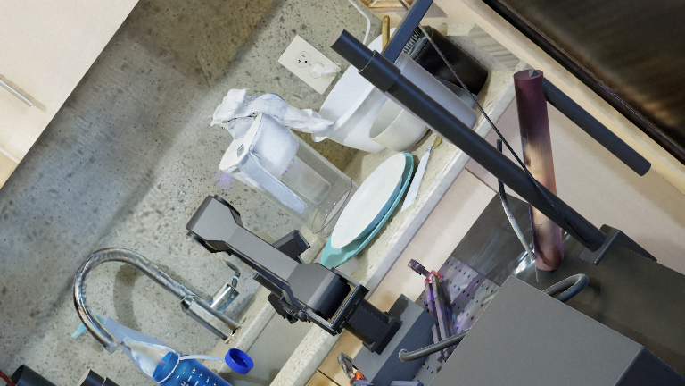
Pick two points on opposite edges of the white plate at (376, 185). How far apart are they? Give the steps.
Actual span ≈ 21.8 cm
Edges: (335, 249), (405, 156)
Apparent span = √((405 − 335)² + (249 − 156)²) = 116 px
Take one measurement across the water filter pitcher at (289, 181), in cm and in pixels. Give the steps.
Actual span ≈ 13.7 cm
Edges: (274, 204), (313, 148)
Apparent span = √((313 − 274)² + (204 − 148)²) = 68 px
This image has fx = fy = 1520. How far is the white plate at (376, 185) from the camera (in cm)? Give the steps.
Depth = focal length × actual span / apparent span = 1520 × 21.8 / 116 = 285.7 cm
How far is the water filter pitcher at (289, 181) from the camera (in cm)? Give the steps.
Depth = focal length × actual span / apparent span = 1520 × 13.7 / 68 = 306.2 cm
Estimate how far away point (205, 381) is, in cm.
307.4
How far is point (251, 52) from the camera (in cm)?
325.7
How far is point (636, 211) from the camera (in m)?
2.85
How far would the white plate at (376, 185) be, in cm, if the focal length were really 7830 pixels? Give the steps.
Depth = focal length × actual span / apparent span = 7830 × 21.8 / 116 = 1471.5 cm
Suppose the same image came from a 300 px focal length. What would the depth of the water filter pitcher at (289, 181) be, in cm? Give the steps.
Depth = focal length × actual span / apparent span = 300 × 13.7 / 68 = 60.4 cm
